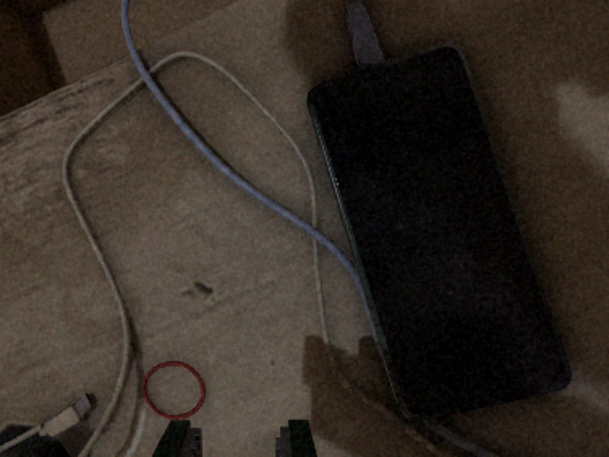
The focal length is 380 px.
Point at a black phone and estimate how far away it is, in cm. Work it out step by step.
Location: (464, 303)
Opposite edges: (377, 63), (490, 406)
Span in the image = sqrt((490 - 377)^2 + (406 - 63)^2) = 361 px
Real span: about 16.6 cm
Distance = focal length * real span / span in the image = 380 * 16.6 / 361 = 17.5 cm
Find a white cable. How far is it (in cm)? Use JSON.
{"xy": [89, 235], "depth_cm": 20.0}
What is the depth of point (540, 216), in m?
0.181
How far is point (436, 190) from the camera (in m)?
0.176
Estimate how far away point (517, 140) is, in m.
0.184
